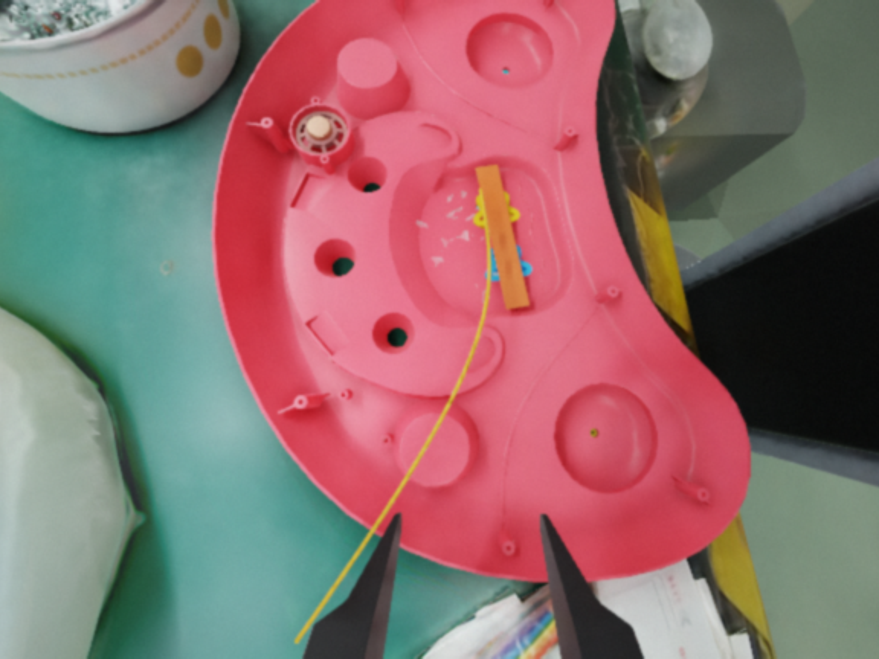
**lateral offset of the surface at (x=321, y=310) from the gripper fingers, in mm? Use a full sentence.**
The off-center distance of the surface at (x=321, y=310) from the gripper centerline is 75 millimetres left.

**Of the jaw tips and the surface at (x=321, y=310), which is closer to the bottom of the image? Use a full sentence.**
The jaw tips are nearer the bottom of the image than the surface at (x=321, y=310).

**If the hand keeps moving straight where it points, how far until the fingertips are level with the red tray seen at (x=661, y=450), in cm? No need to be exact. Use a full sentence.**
The approach depth from the fingertips to the red tray seen at (x=661, y=450) is about 6 centimetres.

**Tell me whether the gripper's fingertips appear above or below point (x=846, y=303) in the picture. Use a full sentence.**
The gripper's fingertips appear below point (x=846, y=303) in the picture.

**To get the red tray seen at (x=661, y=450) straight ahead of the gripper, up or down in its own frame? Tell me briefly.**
Move down.

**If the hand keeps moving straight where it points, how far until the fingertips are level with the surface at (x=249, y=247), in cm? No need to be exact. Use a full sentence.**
To be level with the surface at (x=249, y=247), the gripper must still advance 10 centimetres.

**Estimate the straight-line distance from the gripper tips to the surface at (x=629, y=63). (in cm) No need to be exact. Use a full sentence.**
The Euclidean distance from the gripper fingertips to the surface at (x=629, y=63) is 30 centimetres.

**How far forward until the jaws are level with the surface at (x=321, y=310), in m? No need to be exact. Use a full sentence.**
The forward offset of the surface at (x=321, y=310) from the gripper's fingertips along the gripper's pointing direction is 0.08 metres.

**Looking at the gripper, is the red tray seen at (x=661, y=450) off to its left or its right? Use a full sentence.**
To reach the red tray seen at (x=661, y=450), the hand has to go right.

